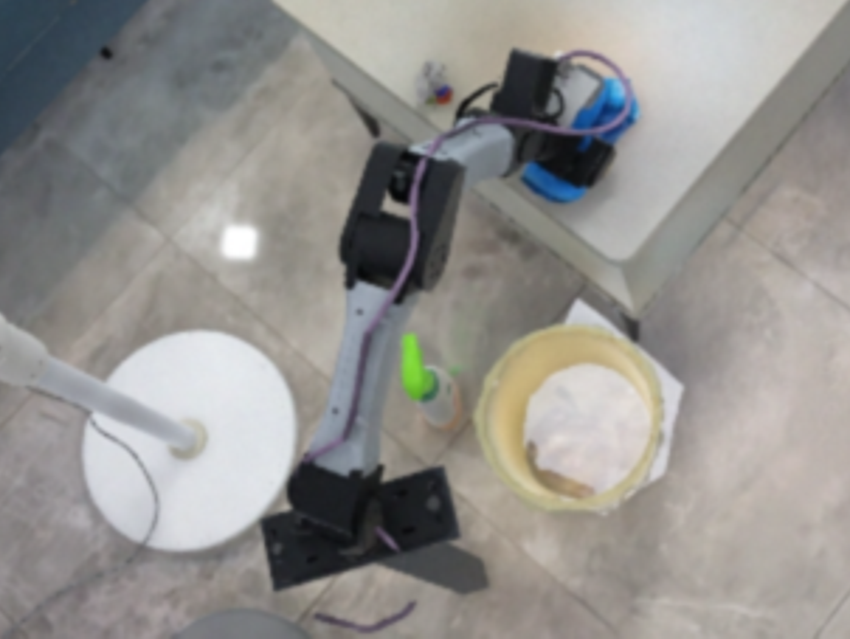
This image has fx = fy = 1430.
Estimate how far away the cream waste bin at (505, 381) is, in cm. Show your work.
Real size ≈ 25.7 cm
Edge pixels: (472, 419), (663, 419)
Size in pixels = 663 - 472 = 191 px
Distance from the camera = focal length · real size / size in pixels = 1430 · 25.7 / 191 = 192.4 cm
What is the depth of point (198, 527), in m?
2.221
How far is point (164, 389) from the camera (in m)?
2.294
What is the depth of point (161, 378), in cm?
230.2
